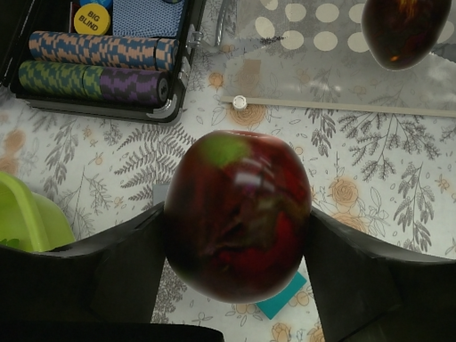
| end effector tip to the blue playing cards @ (x=166, y=6) distance | 30.4 cm |
